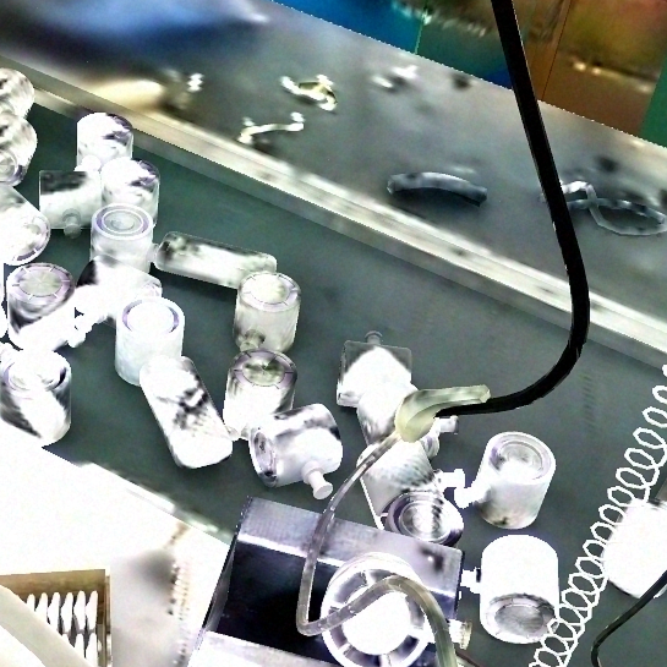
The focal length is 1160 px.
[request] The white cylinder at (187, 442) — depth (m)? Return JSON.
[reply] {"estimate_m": 0.842}
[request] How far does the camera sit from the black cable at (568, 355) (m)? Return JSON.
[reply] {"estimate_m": 0.558}
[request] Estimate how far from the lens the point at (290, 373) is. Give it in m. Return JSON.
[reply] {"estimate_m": 0.899}
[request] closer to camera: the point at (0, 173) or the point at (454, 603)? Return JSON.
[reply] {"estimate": "point at (454, 603)"}
